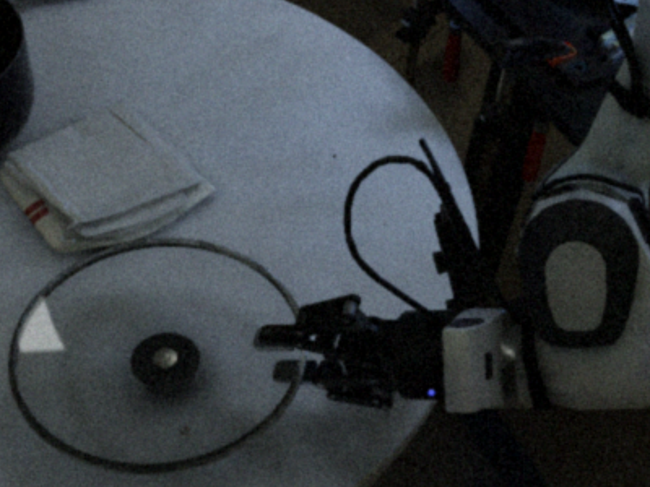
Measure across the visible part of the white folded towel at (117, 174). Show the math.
True span ≈ 16.5 cm
Edge pixels: (29, 217), (175, 147)
Apparent span = √((175 − 29)² + (217 − 147)²) = 162 px
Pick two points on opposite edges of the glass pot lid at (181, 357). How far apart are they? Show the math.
True span ≈ 24.7 cm
Edge pixels: (8, 357), (306, 357)
Apparent span = 306 − 8 = 298 px
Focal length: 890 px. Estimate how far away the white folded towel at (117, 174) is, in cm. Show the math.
Distance from the camera = focal length × true span / apparent span = 890 × 16.5 / 162 = 90.6 cm
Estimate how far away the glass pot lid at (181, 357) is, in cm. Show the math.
Distance from the camera = focal length × true span / apparent span = 890 × 24.7 / 298 = 73.8 cm
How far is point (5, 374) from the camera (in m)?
0.79
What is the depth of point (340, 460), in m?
0.78
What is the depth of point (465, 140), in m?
2.19
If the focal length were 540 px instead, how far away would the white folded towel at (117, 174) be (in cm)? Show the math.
Distance from the camera = focal length × true span / apparent span = 540 × 16.5 / 162 = 55.0 cm
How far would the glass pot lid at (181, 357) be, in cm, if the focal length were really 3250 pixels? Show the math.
Distance from the camera = focal length × true span / apparent span = 3250 × 24.7 / 298 = 269.4 cm
